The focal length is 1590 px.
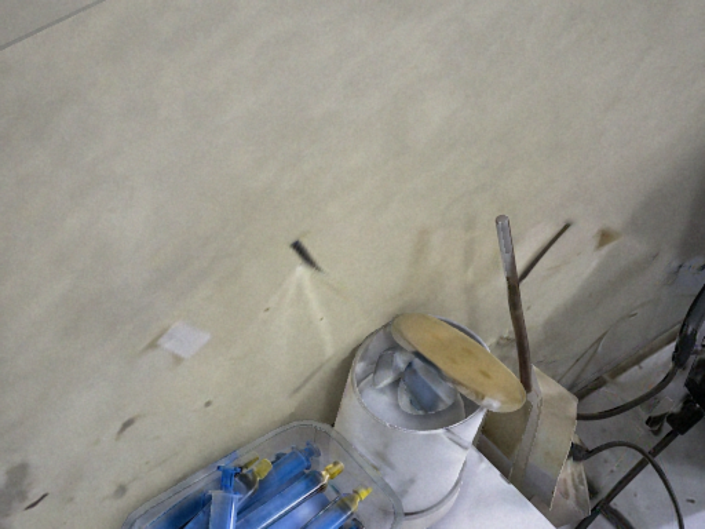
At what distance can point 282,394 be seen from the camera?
1.021 metres

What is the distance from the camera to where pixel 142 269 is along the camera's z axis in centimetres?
82.0

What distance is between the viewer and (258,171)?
32.41 inches

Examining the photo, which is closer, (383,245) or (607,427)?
(383,245)

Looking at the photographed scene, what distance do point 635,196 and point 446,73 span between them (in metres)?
0.324

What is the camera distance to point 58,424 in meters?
0.875

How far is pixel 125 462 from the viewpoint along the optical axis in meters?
0.953

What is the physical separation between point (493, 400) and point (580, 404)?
0.350 m

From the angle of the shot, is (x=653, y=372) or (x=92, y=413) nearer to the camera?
(x=92, y=413)

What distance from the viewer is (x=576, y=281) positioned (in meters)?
1.194

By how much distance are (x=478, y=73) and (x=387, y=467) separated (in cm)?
27.7

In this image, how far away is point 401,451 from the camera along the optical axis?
1009mm

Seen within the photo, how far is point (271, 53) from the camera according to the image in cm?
75.9

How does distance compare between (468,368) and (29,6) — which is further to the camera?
(468,368)

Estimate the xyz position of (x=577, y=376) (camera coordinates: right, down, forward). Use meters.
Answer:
(0.190, 0.095, 1.342)

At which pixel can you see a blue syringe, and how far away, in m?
(223, 504), 0.980 m

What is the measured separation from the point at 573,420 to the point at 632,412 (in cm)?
25.0

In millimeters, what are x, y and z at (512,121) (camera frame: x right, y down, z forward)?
(97, -86, 957)
